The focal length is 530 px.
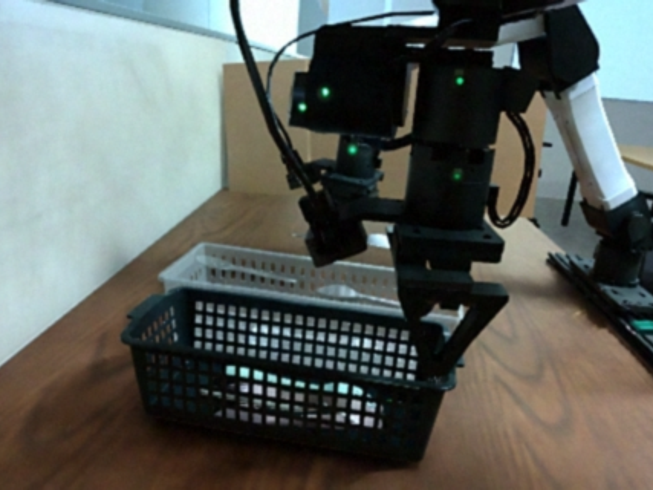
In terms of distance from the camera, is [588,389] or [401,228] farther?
[588,389]

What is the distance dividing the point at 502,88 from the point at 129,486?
1.313ft

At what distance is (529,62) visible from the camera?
0.723 m

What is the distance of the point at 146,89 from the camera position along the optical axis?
34.17 inches

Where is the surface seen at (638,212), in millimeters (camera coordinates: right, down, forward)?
(454, -48, 767)

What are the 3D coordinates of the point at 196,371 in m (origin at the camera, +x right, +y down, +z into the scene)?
(-0.113, 0.109, 0.460)

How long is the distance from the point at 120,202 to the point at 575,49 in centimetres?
67.0

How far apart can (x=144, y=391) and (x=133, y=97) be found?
517mm

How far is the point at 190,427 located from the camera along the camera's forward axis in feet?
1.599

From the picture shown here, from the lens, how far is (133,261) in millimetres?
873

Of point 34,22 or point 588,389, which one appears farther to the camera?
point 588,389

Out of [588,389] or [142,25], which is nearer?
[588,389]

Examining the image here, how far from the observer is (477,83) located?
0.323 meters

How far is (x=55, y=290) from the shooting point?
653 mm

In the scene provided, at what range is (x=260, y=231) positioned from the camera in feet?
3.541

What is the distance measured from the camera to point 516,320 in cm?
76.4

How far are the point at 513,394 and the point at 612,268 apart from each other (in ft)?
1.137
